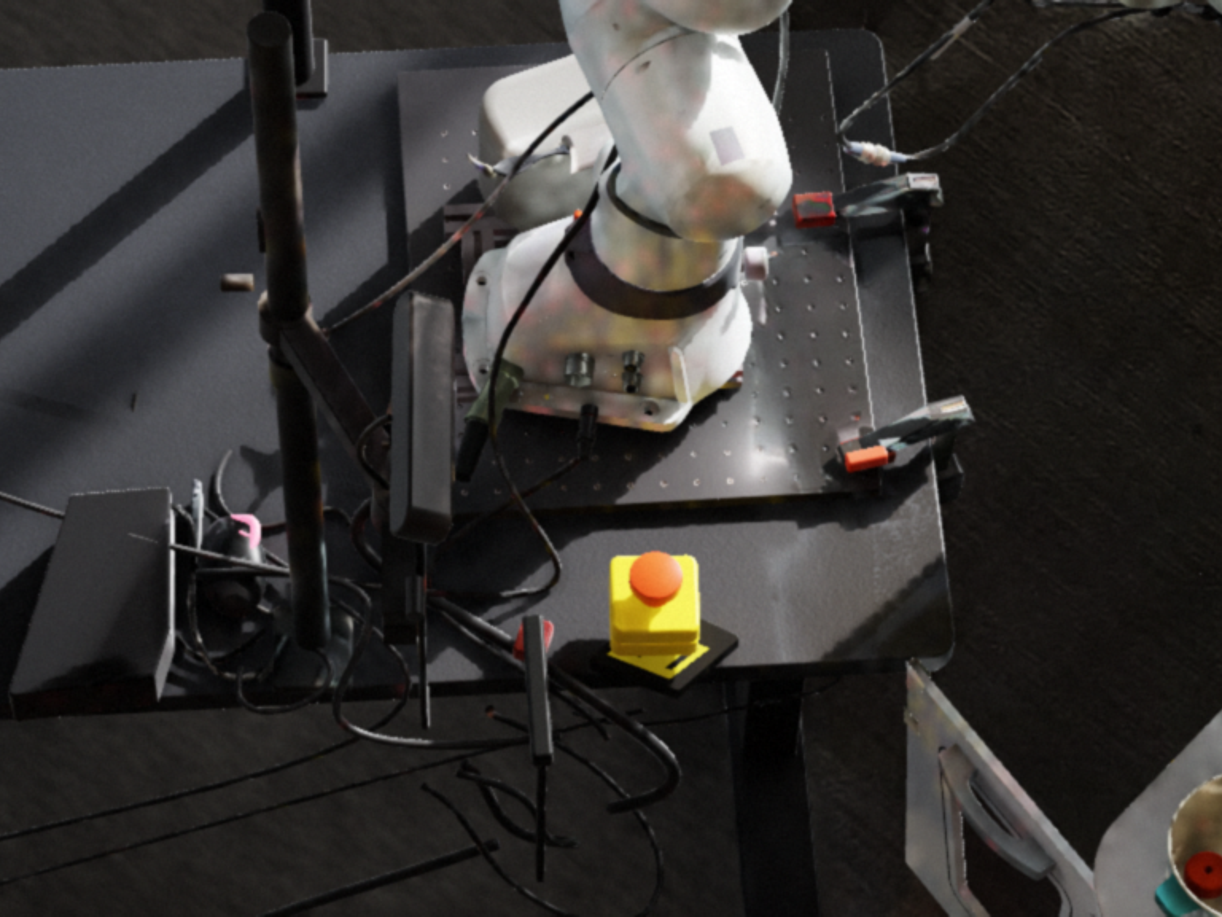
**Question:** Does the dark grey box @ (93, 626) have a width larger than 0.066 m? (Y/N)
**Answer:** Y

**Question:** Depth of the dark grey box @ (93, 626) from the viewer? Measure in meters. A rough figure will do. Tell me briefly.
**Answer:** The distance from the camera to the dark grey box @ (93, 626) is 3.3 m.

